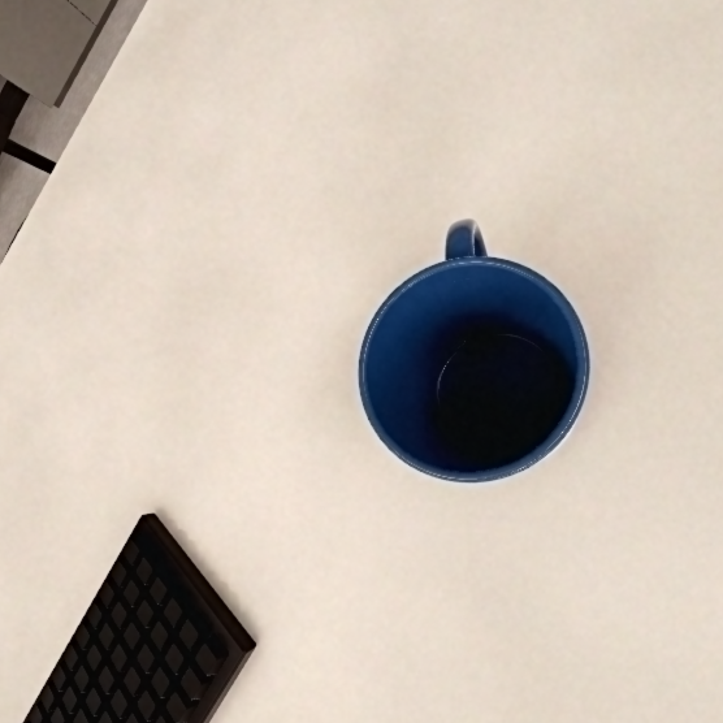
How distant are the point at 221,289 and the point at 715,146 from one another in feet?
1.059

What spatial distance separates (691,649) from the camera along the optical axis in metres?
0.172

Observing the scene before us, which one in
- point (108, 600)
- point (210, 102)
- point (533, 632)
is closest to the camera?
point (533, 632)

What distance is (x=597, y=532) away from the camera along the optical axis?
19.4cm

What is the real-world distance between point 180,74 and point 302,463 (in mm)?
412

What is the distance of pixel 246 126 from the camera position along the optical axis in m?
0.361

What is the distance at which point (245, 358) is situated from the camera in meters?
0.313

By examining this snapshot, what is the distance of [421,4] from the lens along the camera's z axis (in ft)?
0.987

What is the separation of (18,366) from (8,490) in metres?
0.131

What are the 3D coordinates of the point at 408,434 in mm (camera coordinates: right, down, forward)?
(20, 31, 171)

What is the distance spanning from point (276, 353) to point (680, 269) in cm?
24.3

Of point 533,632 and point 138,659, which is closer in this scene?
point 533,632

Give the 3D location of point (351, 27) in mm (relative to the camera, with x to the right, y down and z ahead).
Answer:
(-8, -263, 328)

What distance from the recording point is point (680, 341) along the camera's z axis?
19.4 centimetres

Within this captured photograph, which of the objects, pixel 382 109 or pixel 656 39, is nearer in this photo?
pixel 656 39

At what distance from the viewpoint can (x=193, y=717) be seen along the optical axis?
26.0 centimetres

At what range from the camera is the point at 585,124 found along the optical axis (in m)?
0.233
